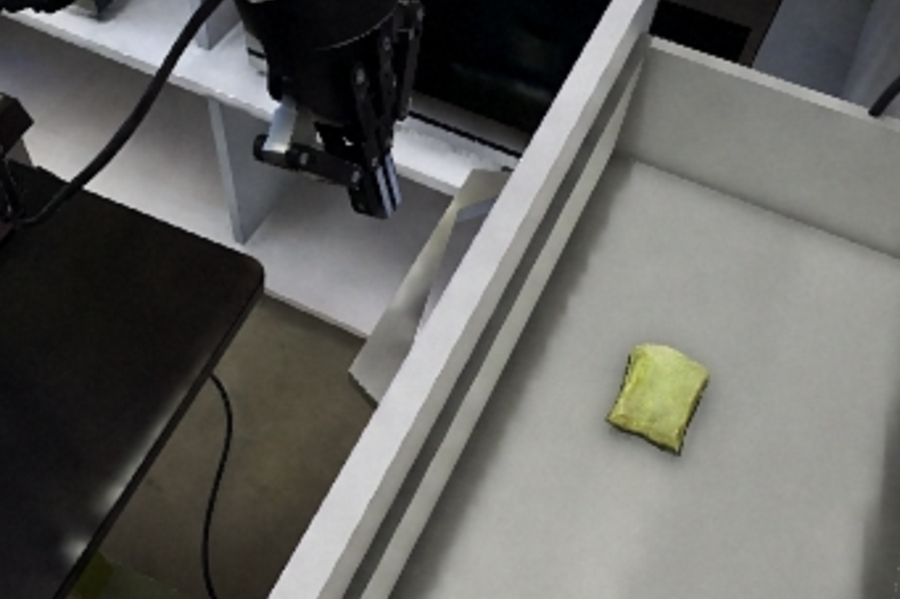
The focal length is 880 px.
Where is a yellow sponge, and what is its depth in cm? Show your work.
Position in the image: (674, 376)
Endpoints: (622, 382), (696, 410)
Apparent span = sqrt((696 - 622)^2 + (410 - 382)^2) = 79 px
Physical span: about 4.8 cm
Depth = focal length * physical span / apparent span = 880 * 4.8 / 79 = 53.5 cm
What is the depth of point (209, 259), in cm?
52.5
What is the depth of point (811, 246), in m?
0.65
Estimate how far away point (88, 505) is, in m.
0.43
